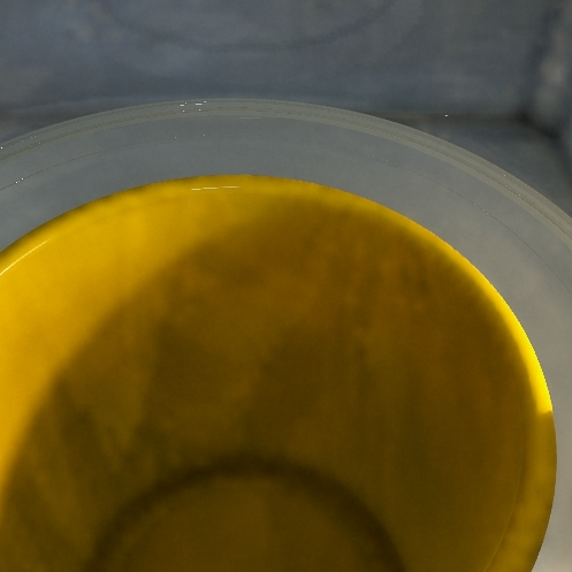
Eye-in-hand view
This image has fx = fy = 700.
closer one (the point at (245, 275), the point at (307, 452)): The point at (245, 275)
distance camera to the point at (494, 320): 93mm
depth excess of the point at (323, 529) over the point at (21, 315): 61mm
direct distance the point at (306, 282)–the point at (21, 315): 48mm
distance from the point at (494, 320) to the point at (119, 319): 65mm
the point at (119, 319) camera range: 124mm
